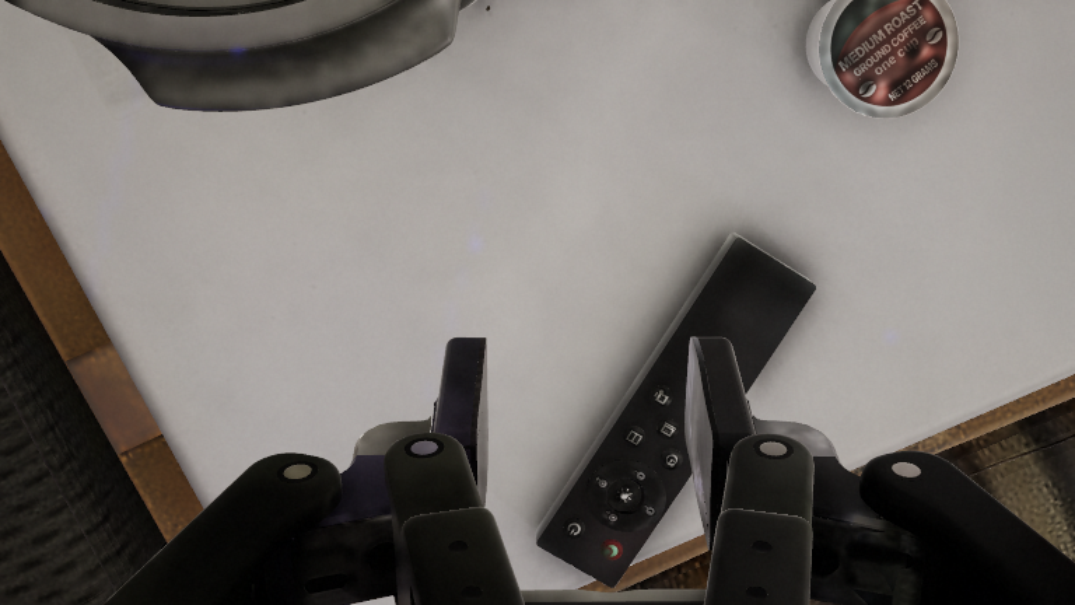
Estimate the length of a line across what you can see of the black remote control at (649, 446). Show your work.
True span ~ 15.1 cm
Edges: (571, 564), (775, 258)
Span in the image = sqrt((775 - 571)**2 + (564 - 258)**2) = 368 px
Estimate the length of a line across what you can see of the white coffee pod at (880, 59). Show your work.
True span ~ 5.6 cm
Edges: (807, 59), (957, 59)
Span in the image = 957 - 807 = 150 px
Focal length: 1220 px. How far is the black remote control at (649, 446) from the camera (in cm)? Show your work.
Distance from the camera = focal length * true span / span in the image = 1220 * 15.1 / 368 = 50.1 cm
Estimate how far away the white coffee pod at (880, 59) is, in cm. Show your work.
Distance from the camera = focal length * true span / span in the image = 1220 * 5.6 / 150 = 45.5 cm
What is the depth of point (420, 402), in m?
0.505
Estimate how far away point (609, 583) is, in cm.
50.8
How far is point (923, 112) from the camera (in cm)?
48.4
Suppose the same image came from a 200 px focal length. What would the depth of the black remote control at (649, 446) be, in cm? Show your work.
Distance from the camera = focal length * true span / span in the image = 200 * 15.1 / 368 = 8.2 cm
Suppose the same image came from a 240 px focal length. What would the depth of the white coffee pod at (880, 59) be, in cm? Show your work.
Distance from the camera = focal length * true span / span in the image = 240 * 5.6 / 150 = 9.0 cm
